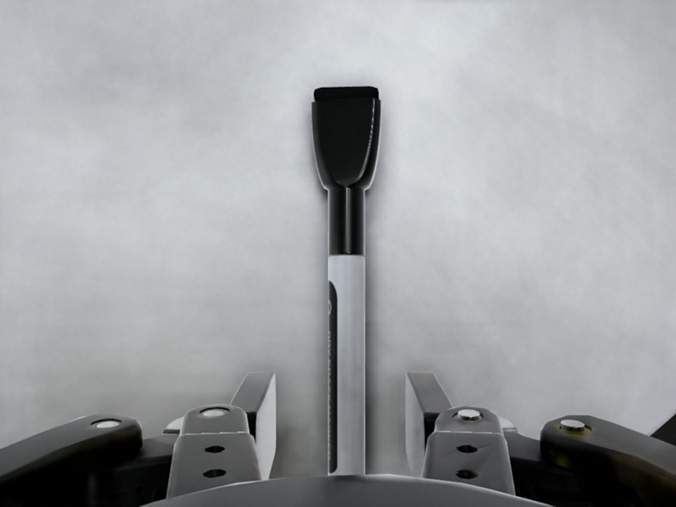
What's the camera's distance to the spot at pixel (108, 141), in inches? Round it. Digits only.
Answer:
7
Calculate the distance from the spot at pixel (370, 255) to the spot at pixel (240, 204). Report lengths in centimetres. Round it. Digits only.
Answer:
4
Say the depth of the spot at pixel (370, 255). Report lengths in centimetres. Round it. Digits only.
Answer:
18
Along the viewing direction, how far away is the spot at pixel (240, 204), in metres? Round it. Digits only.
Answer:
0.19
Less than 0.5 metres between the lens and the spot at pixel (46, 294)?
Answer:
Yes.
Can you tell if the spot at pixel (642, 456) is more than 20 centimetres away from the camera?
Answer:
No.
